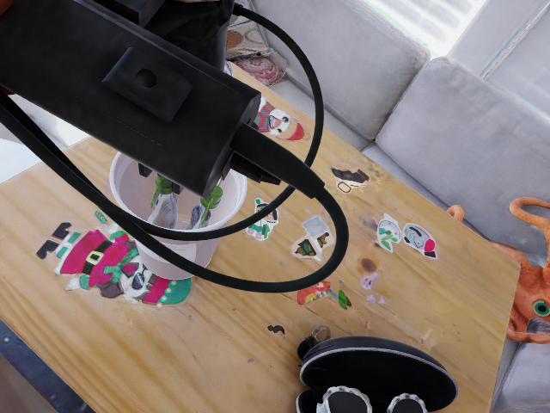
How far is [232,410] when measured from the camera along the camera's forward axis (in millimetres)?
339

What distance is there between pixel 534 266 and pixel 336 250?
1209 millimetres

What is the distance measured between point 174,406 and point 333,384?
0.163 m

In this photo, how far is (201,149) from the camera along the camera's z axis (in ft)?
0.386

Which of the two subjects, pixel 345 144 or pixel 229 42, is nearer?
pixel 345 144

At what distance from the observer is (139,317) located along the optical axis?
0.364 meters

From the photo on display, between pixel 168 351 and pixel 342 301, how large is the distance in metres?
0.211

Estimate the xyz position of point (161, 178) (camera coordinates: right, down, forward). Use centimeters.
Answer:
(-10.1, -2.5, 30.8)

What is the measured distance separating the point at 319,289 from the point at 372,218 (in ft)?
0.501

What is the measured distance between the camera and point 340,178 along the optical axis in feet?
1.815

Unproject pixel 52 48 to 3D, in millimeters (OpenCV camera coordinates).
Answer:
(-77, -55, 121)

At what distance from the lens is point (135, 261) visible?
1.294ft

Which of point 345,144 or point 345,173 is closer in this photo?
point 345,173

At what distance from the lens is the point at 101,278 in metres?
0.375

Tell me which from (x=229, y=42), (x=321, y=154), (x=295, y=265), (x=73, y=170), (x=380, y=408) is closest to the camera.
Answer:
(x=73, y=170)

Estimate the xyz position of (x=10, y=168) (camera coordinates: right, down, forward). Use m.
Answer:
(-0.696, -0.101, 0.917)

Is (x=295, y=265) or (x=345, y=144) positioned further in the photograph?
(x=345, y=144)

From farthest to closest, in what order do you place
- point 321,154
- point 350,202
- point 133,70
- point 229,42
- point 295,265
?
1. point 229,42
2. point 321,154
3. point 350,202
4. point 295,265
5. point 133,70

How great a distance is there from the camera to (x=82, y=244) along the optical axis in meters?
0.389

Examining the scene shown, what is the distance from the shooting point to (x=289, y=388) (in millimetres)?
364

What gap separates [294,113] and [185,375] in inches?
17.45

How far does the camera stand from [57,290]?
1.173 feet

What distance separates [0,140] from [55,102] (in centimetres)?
109.9
